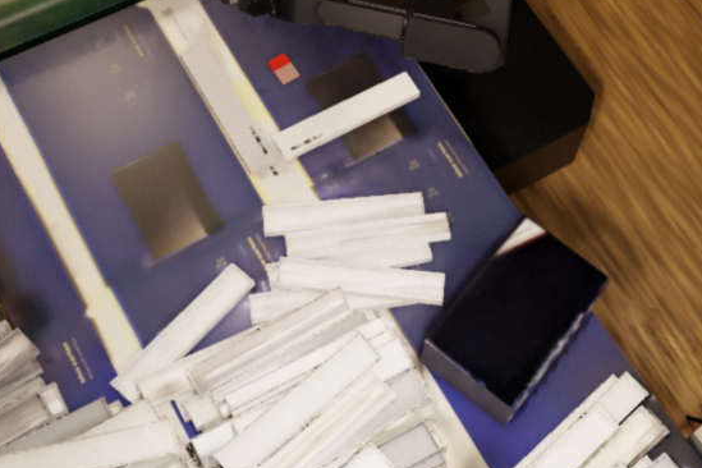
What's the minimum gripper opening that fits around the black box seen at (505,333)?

Close to 0.19m.

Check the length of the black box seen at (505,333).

I'd guess 0.32m.

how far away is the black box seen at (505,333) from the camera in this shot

Close to 1.89m.

